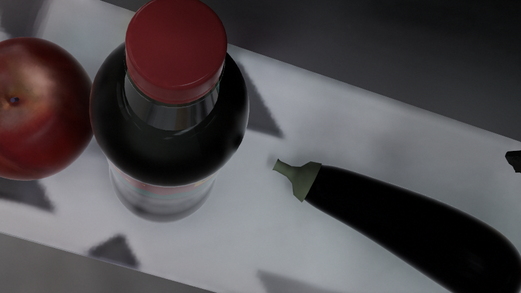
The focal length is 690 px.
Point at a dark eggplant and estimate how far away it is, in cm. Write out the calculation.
Pixel: (444, 242)
Edges: (384, 249), (418, 192)
Size in pixels = √((418 − 384)² + (249 − 192)²) = 66 px
Physical size ≈ 4.0 cm
Depth = focal length × physical size ÷ size in pixels = 690 × 4.0 ÷ 66 = 41.8 cm
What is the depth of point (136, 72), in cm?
20.6
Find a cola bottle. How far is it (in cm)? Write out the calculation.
Pixel: (137, 137)
Edges: (92, 126), (241, 143)
Size in pixels = √((241 − 92)² + (143 − 126)²) = 150 px
Physical size ≈ 5.8 cm
Depth = focal length × physical size ÷ size in pixels = 690 × 5.8 ÷ 150 = 26.7 cm
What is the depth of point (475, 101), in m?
0.405
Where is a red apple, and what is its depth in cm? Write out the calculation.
Pixel: (6, 119)
Edges: (20, 36), (22, 180)
Size in pixels = √((22 − 20)² + (180 − 36)²) = 144 px
Physical size ≈ 8.1 cm
Depth = focal length × physical size ÷ size in pixels = 690 × 8.1 ÷ 144 = 38.8 cm
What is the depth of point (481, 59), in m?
0.349
